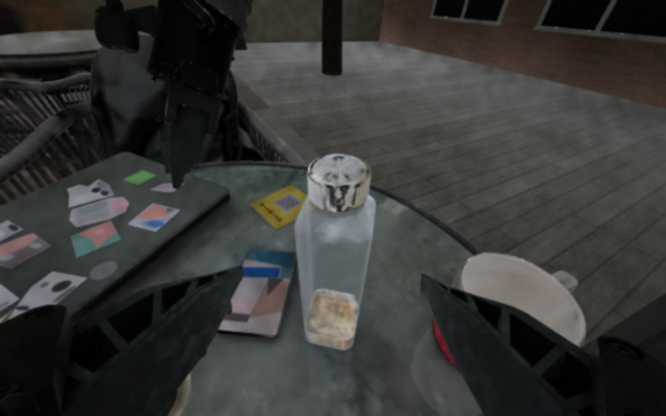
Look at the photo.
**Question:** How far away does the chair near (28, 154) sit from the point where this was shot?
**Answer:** 549 mm

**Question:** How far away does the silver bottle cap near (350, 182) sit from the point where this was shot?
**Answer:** 140 mm

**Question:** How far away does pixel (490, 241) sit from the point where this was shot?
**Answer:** 1392 mm

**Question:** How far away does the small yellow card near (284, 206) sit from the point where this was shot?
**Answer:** 416 mm

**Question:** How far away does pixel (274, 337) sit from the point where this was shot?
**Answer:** 258 mm

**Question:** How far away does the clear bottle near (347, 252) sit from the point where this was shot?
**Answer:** 158 mm

